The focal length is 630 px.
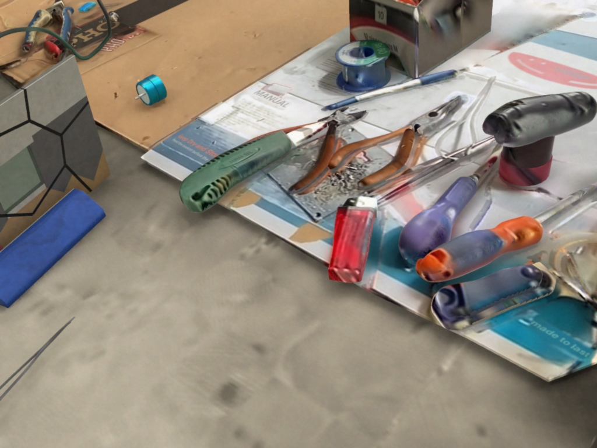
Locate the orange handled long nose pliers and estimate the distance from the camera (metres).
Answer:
(431, 118), 0.556 metres

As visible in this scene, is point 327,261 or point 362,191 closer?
point 327,261

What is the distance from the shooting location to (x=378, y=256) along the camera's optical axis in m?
0.447

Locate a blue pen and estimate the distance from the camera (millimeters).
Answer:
[396,88], 603 millimeters

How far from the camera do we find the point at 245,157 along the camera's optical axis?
0.529 metres

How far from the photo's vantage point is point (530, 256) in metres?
0.428

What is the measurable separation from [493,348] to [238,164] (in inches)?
9.92

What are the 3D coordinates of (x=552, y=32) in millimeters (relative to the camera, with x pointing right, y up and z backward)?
(267, 201, -660)

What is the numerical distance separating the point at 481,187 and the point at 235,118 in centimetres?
24.8

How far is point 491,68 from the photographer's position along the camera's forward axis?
0.618 meters

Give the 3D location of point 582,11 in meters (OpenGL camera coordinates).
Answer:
(0.311, 0.233, -0.691)

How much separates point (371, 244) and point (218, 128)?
22.0 centimetres

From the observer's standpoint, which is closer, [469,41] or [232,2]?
[469,41]

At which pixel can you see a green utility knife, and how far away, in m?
(219, 172), 0.515 m

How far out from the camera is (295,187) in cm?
50.7

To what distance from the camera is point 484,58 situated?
635mm

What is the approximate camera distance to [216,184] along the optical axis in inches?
19.83

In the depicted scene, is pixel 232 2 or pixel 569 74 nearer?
pixel 569 74

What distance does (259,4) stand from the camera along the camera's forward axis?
81.5 centimetres
